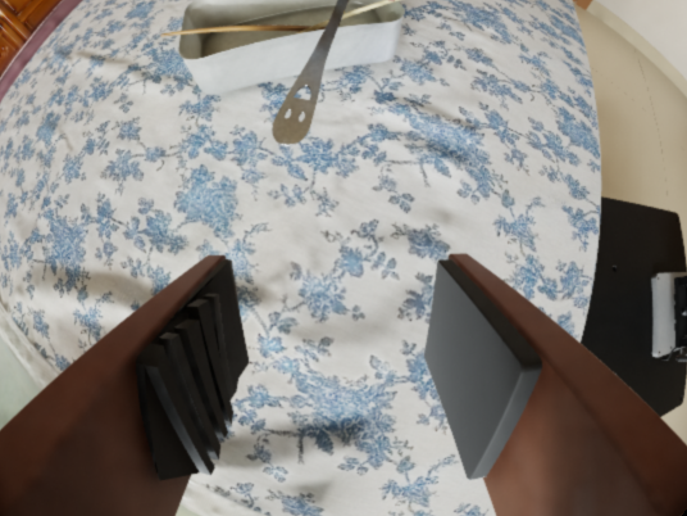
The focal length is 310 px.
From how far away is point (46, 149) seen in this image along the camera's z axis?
253 mm

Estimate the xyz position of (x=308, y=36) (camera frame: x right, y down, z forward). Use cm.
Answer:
(-2.8, -18.9, 21.6)

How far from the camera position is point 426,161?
0.817ft

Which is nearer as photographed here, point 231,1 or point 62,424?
point 62,424

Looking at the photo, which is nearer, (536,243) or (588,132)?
(536,243)

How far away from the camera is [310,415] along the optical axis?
0.214 meters

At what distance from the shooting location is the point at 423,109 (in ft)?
0.849

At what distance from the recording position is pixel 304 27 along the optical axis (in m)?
0.250

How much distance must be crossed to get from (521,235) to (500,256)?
0.030 metres

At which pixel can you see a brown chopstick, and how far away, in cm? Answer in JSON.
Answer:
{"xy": [250, 27], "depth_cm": 23.2}

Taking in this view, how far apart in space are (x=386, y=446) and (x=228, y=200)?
23.5cm

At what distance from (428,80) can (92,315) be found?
0.400 meters

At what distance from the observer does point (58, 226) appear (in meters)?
0.235

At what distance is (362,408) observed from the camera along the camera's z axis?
0.707 ft

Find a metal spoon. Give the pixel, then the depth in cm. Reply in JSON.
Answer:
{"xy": [289, 131], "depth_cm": 13.4}

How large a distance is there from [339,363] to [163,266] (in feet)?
0.540

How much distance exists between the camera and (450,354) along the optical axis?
0.053 meters

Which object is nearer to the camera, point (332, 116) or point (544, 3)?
point (332, 116)

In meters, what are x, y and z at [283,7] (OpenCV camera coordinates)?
(-0.067, -0.296, 0.275)
